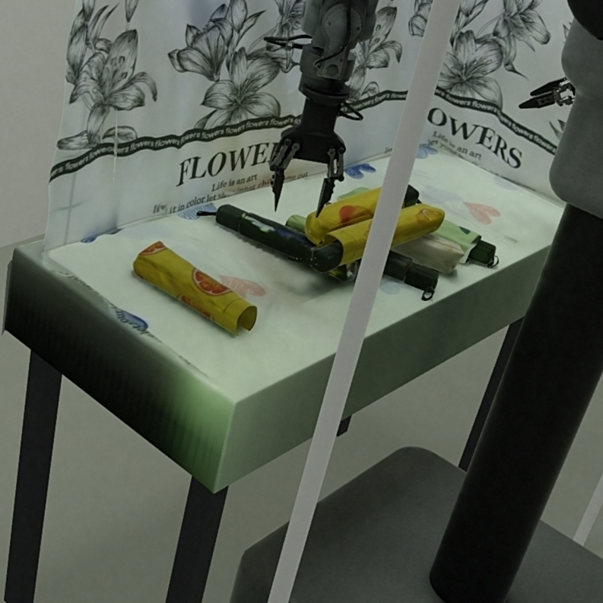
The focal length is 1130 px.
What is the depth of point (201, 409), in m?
1.486
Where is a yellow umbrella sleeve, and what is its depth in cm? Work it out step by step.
Location: (169, 278)
Edges: (140, 252), (251, 329)
Size in pixels = √((251 - 140)² + (329 - 252)²) = 135 px
Actual size ≈ 20.4 cm
Depth = focal length · actual size / size in pixels = 1130 · 20.4 / 135 = 170.8 cm
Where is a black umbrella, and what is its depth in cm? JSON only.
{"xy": [329, 258], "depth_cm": 167.8}
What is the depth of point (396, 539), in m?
1.985
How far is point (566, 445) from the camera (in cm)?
168.7
